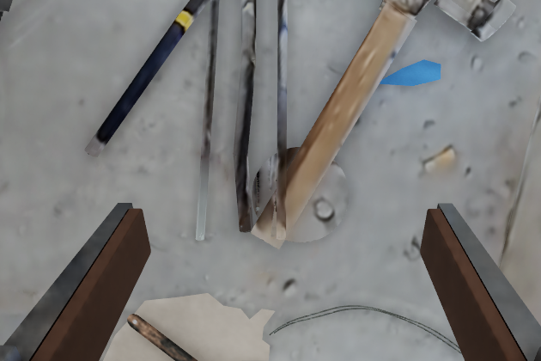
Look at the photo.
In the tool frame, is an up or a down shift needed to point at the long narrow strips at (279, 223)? Down
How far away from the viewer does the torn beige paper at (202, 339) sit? 0.347 meters
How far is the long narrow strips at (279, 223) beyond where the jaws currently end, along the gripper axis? 0.143 meters
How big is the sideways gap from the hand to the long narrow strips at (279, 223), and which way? Left 0.008 meters
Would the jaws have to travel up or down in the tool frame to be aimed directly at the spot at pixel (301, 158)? Down
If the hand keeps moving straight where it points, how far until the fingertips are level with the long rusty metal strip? 0.136 meters
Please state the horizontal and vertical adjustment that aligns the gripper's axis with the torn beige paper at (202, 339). Left 0.078 meters, down 0.229 meters
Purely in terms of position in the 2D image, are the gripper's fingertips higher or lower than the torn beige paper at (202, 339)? Higher
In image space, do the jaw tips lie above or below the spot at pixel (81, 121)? Below
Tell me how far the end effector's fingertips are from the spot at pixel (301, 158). 0.197 meters
